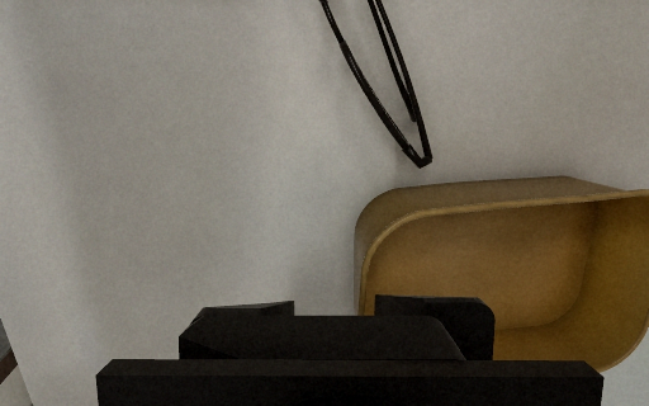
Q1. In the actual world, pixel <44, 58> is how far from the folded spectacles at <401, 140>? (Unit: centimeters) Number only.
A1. 16.0

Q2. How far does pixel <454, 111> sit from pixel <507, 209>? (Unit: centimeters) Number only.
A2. 6.8

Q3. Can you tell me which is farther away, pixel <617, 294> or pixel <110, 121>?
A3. pixel <617, 294>

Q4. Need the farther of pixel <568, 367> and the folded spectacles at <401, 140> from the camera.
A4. folded spectacles at <401, 140>

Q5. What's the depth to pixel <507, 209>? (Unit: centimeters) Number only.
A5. 21.4

